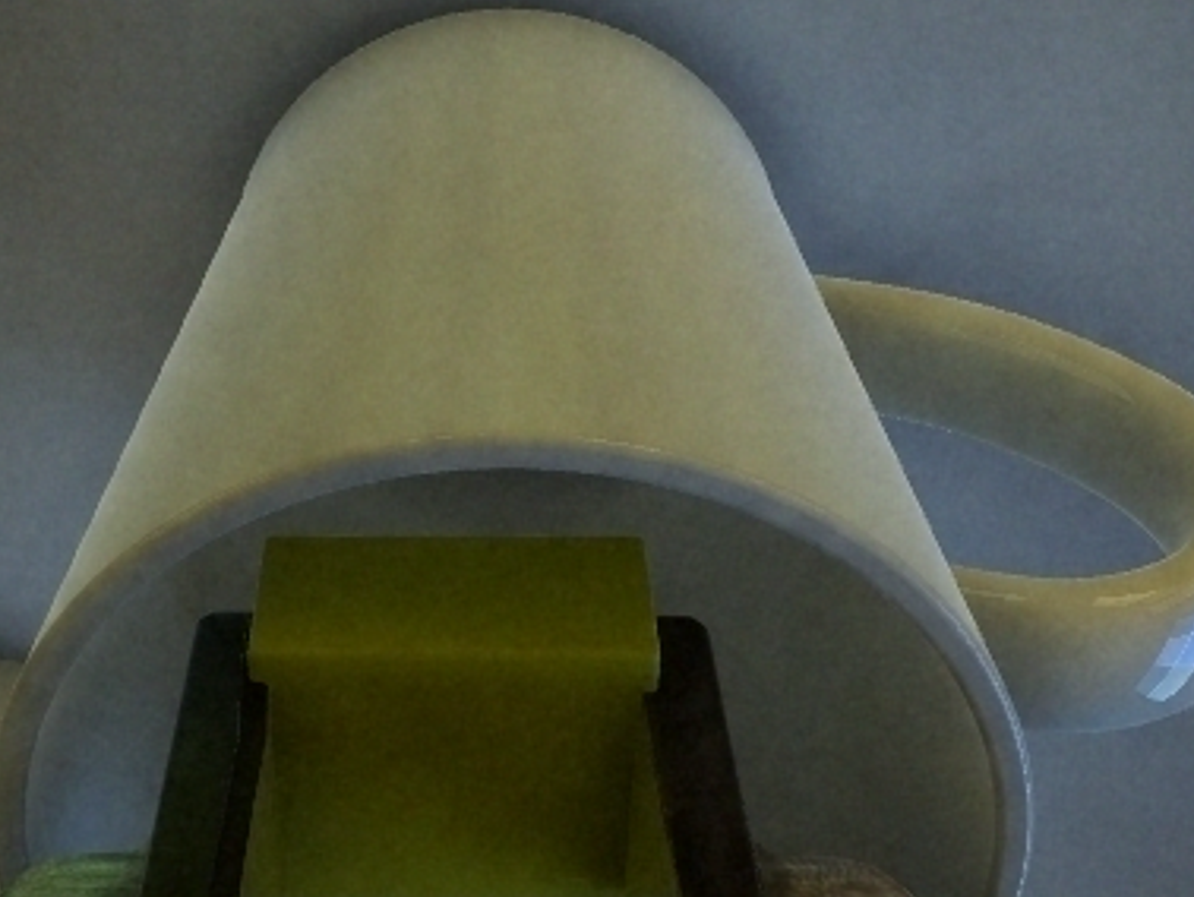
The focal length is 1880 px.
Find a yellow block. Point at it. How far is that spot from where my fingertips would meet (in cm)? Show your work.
Where the fingertips would meet: pixel (453, 688), depth ≈ 16.4 cm
Yellow block: pixel (450, 765), depth ≈ 15.2 cm
Ahead = object depth − fingertip depth = 15.2 − 16.4 = -1.2 cm
Right of the fingertips ≈ 0.0 cm
Down from the fingertips ≈ 0.5 cm
Total distance = √(ahead² + right² + down²) = √((-1.2)² + 0.0² + 0.5²) = 1.3 cm
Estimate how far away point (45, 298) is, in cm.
24.2
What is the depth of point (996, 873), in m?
0.149
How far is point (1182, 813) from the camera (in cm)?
28.8
